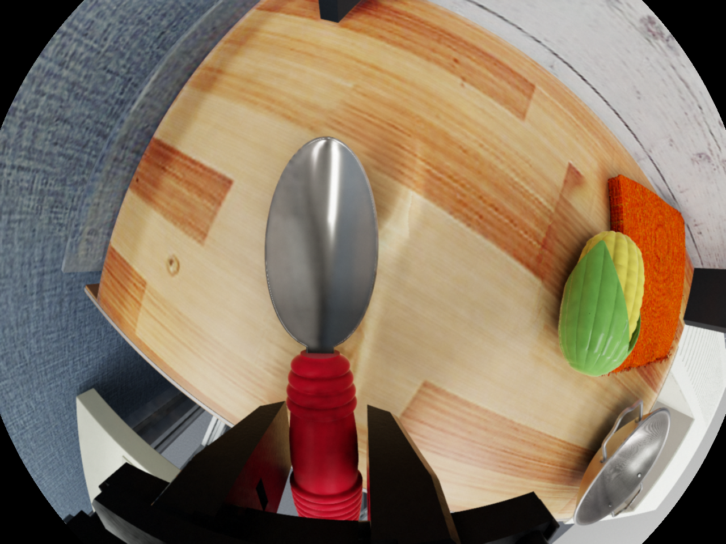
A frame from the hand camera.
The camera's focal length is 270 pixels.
What is the distance between the camera and the spot at pixel 353,38? Round it.
Answer: 10 cm
What's the difference between how far the spot at pixel 271,328 is and how far the spot at pixel 296,262 is from the camera? Round it.
Answer: 3 cm
I want to know how far the silver metal container at 604,456 is from the camera. Round it.
Answer: 8 cm
I'd like the distance from the camera to the spoon at 315,311. Round it.
Answer: 7 cm
Find the depth of the spot at pixel 184,95. Round it.
Answer: 10 cm
